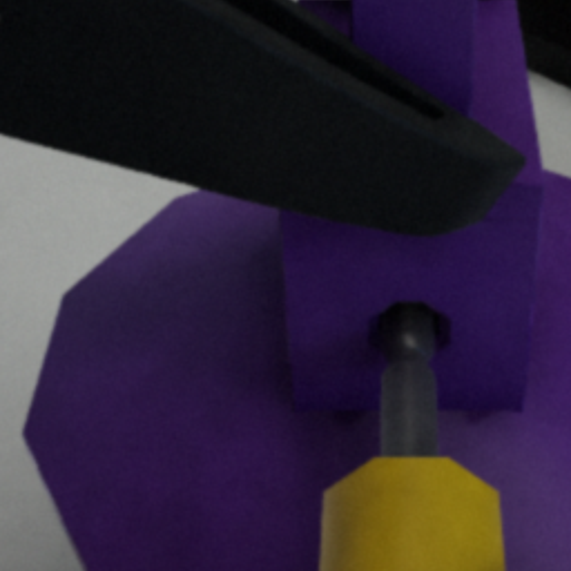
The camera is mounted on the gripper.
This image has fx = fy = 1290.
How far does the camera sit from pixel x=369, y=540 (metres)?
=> Approximately 0.116m.
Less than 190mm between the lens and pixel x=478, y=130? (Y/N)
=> Y.
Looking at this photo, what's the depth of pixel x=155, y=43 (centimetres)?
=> Approximately 11.1cm.
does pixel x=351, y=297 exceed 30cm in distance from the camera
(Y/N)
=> N.
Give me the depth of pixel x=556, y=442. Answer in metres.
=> Approximately 0.153m.
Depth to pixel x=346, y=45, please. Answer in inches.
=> Approximately 4.8in.
